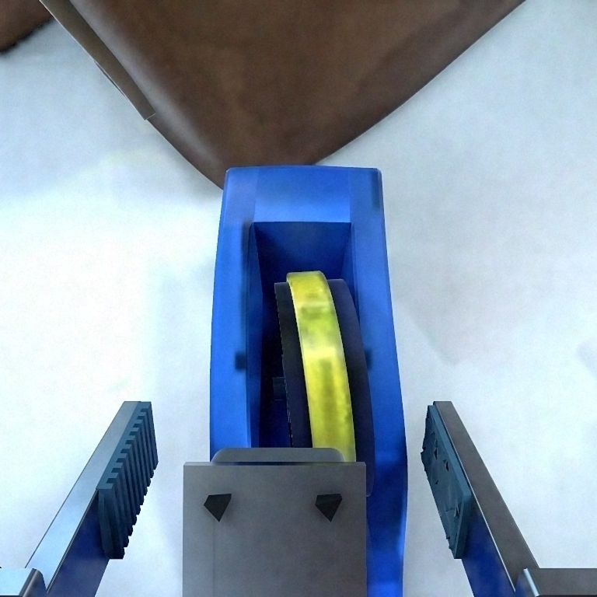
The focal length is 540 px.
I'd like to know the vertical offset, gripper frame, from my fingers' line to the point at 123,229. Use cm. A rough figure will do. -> up by 3
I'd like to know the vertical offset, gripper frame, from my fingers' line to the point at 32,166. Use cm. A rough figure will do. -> up by 6
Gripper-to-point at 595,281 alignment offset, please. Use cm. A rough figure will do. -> right by 15; up by 1
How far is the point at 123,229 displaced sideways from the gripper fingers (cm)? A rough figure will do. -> left by 9
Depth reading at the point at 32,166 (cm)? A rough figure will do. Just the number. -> 30
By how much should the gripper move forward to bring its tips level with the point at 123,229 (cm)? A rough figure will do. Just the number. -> 13
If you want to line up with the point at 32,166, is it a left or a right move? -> left
